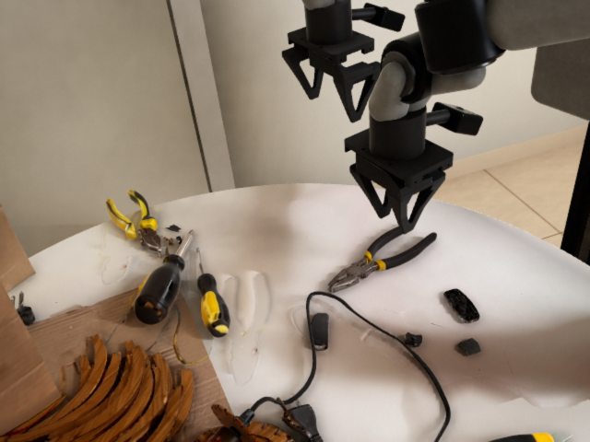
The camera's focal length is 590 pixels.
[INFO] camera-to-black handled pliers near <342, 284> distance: 26.7 in.
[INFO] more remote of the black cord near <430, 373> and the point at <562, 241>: The point at <562, 241>.
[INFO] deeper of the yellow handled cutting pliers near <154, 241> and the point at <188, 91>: The point at <188, 91>.
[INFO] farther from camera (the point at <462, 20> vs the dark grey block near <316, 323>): The dark grey block near <316, 323>.
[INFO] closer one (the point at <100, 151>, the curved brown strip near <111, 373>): The curved brown strip near <111, 373>.
